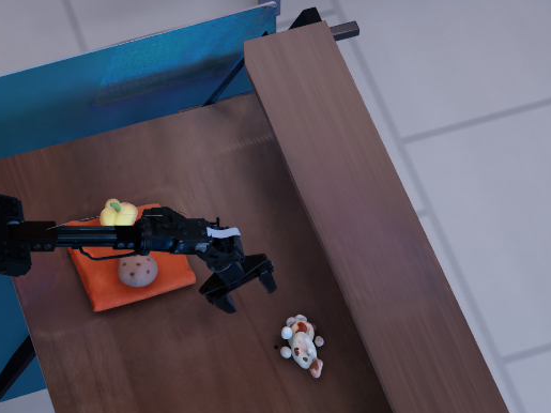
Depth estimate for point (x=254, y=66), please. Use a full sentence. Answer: In camera coordinates, point (x=254, y=66) has a depth of 3.02 m.
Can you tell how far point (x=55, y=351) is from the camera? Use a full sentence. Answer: The photo places point (x=55, y=351) at a depth of 2.90 m.
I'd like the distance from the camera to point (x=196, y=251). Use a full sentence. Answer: Point (x=196, y=251) lies at roughly 2.72 m from the camera.
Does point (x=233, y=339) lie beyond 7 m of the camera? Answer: No.
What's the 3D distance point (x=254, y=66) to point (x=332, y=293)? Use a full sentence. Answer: The estimated distance from point (x=332, y=293) to point (x=254, y=66) is 0.34 m.
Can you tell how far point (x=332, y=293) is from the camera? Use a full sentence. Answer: The z-distance from the camera to point (x=332, y=293) is 2.96 m.
